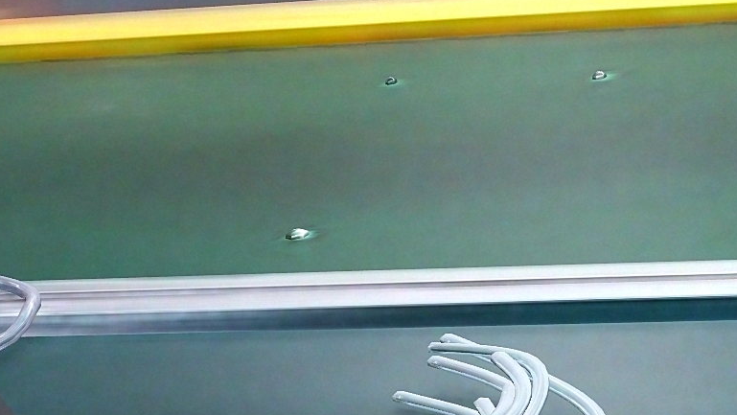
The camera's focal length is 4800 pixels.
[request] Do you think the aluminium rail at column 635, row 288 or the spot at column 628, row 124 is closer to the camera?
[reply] the aluminium rail at column 635, row 288
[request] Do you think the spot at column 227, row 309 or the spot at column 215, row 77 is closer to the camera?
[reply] the spot at column 227, row 309
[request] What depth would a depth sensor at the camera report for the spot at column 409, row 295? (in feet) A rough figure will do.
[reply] 5ft
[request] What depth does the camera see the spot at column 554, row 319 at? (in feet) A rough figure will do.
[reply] 5ft
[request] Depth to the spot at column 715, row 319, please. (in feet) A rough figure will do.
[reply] 5ft
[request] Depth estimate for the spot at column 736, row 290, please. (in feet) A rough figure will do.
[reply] 5ft
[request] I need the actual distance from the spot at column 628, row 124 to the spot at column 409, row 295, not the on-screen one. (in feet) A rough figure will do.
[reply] 1ft
